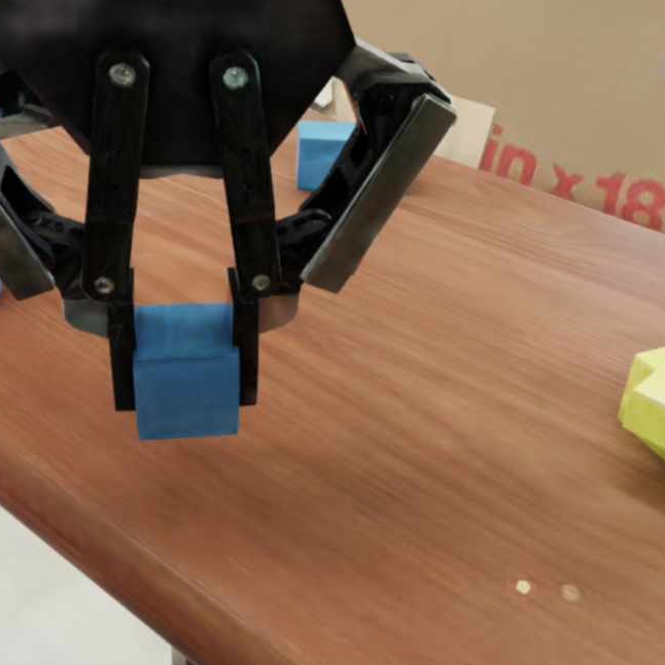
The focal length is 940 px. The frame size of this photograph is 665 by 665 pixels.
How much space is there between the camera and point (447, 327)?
15.24 inches

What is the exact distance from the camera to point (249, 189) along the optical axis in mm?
234

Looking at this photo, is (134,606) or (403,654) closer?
(403,654)

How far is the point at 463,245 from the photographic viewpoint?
0.457 metres

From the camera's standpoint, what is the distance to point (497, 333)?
386 mm

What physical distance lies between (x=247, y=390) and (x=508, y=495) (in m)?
0.091

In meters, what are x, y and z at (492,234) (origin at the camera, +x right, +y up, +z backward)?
(0.080, 0.049, -0.471)

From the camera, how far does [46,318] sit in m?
0.371

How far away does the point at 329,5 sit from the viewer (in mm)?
221

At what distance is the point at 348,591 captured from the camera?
0.258 meters

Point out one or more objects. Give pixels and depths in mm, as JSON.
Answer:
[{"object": "blue cube", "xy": [205, 359], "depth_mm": 262}]

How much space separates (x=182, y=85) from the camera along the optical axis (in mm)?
224

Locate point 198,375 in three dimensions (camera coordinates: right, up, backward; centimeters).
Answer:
(-3.8, -1.2, -26.5)

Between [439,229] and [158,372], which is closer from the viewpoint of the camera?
[158,372]

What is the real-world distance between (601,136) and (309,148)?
16.6 cm

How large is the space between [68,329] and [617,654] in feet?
0.759

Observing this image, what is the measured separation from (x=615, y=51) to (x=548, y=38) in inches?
1.62

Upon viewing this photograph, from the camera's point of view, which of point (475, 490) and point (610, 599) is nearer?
point (610, 599)
